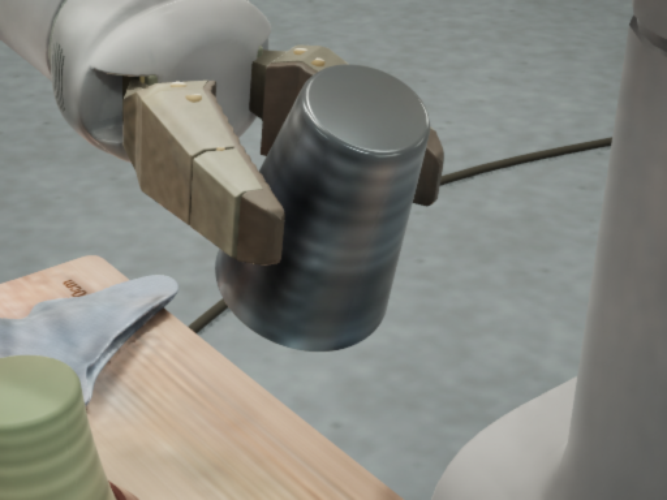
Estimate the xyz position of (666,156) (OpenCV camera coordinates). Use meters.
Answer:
(0.199, -0.056, 0.854)

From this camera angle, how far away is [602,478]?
38.75 inches

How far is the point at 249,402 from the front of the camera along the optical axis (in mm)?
904

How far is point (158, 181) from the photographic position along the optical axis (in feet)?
1.894

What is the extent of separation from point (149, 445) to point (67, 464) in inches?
8.40

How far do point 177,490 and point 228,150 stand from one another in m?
0.333

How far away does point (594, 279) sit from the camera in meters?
0.963

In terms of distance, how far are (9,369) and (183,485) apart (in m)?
0.191

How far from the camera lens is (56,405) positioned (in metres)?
0.644

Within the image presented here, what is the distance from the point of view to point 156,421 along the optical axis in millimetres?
888

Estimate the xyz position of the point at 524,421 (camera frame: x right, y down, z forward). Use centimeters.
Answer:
(15.4, 13.9, 115.5)

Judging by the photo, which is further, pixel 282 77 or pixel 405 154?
pixel 282 77

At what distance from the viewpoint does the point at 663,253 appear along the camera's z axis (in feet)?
2.888

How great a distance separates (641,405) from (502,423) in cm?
23.4

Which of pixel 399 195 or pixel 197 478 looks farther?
pixel 197 478

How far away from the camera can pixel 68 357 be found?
0.940 meters

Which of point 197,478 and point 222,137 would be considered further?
point 197,478
